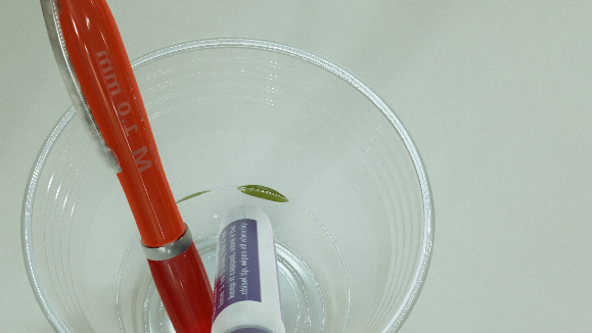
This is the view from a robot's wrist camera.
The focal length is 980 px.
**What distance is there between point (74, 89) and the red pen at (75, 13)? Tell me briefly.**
Roughly 1.7 cm.

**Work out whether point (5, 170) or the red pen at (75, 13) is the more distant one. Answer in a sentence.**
I'd go with point (5, 170).

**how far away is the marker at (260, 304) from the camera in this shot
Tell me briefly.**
Roughly 21.4 cm from the viewpoint.

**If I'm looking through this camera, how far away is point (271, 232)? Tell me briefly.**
Estimated at 27.9 cm.

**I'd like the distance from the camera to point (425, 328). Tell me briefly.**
Roughly 29.2 cm.

